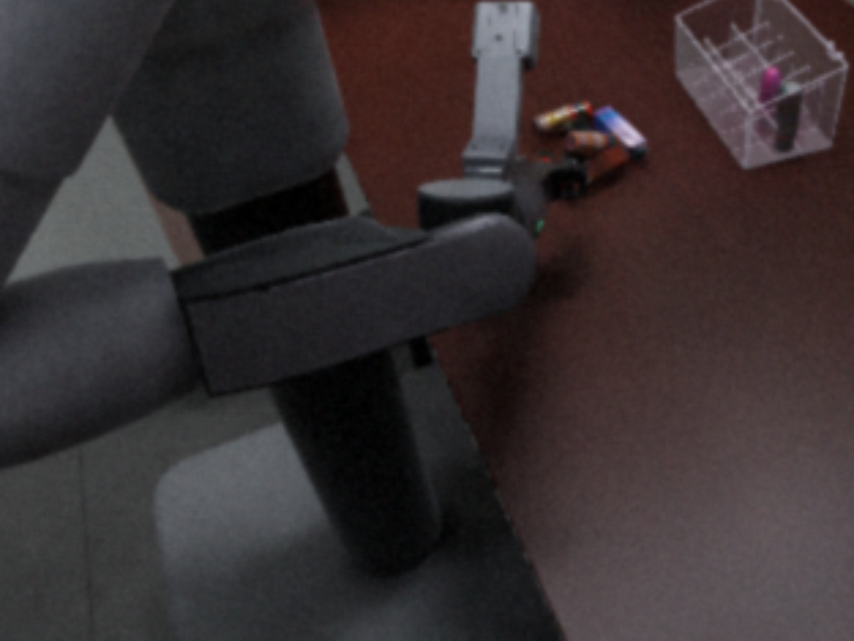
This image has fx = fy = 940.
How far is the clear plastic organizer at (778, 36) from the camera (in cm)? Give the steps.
Actual size ≈ 12.8 cm
Edges: (706, 115), (818, 35)
Apparent size = √((818 − 706)² + (115 − 35)²) = 138 px
Distance from the camera = focal length × actual size ÷ apparent size = 940 × 12.8 ÷ 138 = 87.2 cm
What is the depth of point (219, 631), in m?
1.120
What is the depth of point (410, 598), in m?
1.127
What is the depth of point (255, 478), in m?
1.268
